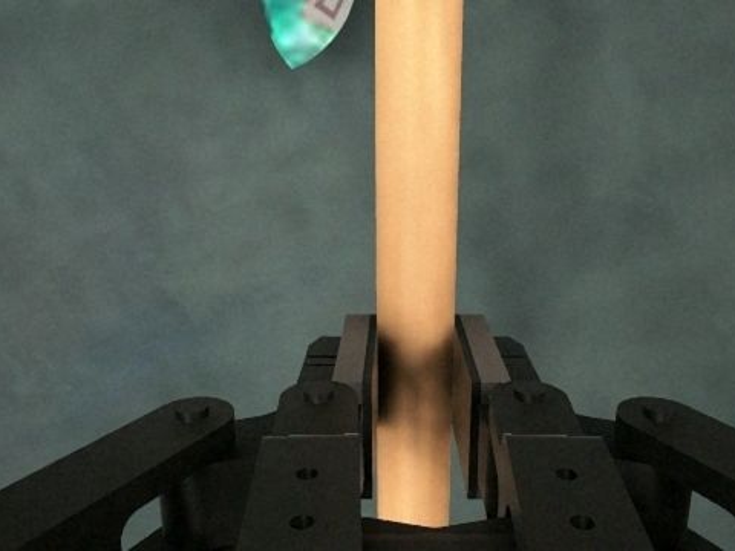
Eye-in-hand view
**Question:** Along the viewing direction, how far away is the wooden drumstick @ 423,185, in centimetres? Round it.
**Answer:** 13 centimetres or so.

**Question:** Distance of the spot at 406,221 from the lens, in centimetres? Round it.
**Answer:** Its depth is about 13 centimetres.

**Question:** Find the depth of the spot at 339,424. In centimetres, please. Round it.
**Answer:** Roughly 10 centimetres from the viewpoint.

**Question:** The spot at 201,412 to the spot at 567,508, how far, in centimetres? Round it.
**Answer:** 5 centimetres

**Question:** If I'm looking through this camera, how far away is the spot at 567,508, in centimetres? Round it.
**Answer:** Estimated at 8 centimetres.

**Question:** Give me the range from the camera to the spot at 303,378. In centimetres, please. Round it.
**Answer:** Looks like 13 centimetres.

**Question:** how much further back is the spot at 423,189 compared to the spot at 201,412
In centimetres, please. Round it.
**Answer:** 3 centimetres.

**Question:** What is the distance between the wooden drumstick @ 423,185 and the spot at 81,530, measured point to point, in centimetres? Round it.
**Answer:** roughly 8 centimetres

